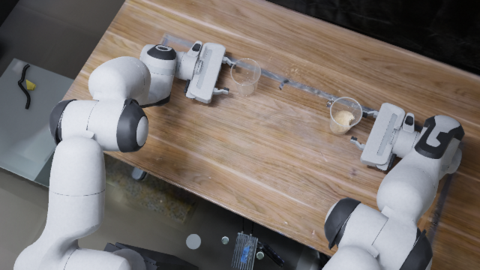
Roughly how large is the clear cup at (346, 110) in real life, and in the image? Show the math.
Actual span ≈ 11.0 cm
Endpoints: (346, 96), (346, 132)
Span in the image = 132 − 96 = 36 px
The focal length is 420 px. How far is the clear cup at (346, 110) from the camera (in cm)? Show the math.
Depth = focal length × actual span ÷ span in the image = 420 × 11.0 ÷ 36 = 128.3 cm
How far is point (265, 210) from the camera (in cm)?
128.1
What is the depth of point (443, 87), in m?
1.377
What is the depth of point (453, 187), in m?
1.272
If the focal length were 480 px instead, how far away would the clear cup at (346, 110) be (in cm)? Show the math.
Depth = focal length × actual span ÷ span in the image = 480 × 11.0 ÷ 36 = 146.7 cm
